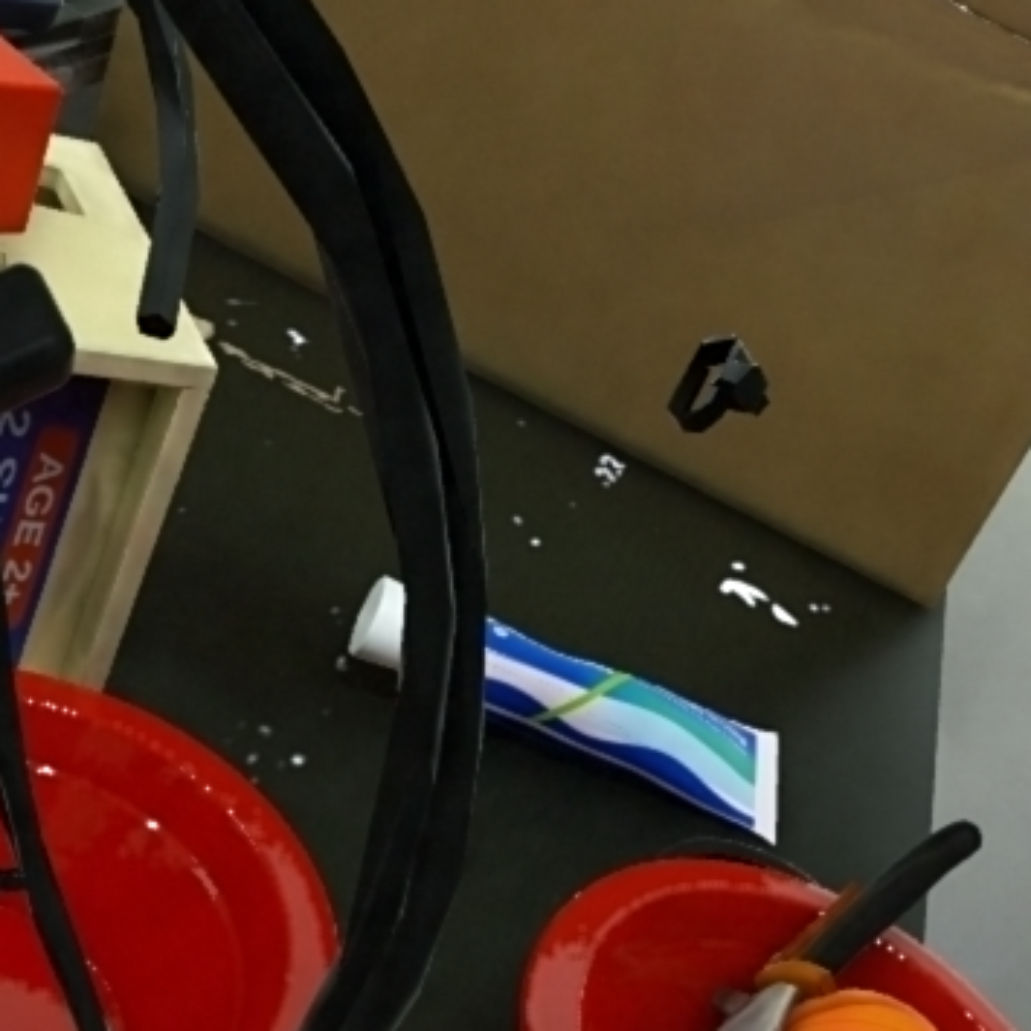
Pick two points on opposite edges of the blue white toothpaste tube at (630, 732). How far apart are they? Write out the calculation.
Physical span ≈ 3.4 cm
Edge pixels: (615, 769), (651, 685)
Span in pixels = sqrt((651 - 615)^2 + (769 - 685)^2) = 91 px
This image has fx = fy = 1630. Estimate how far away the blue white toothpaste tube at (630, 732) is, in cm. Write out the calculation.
Depth = focal length * physical span / span in pixels = 1630 * 3.4 / 91 = 60.9 cm
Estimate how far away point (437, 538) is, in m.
0.14
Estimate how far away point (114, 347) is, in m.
0.43
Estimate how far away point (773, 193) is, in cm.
78.2
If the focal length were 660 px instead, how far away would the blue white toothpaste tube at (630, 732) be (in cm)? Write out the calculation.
Depth = focal length * physical span / span in pixels = 660 * 3.4 / 91 = 24.7 cm
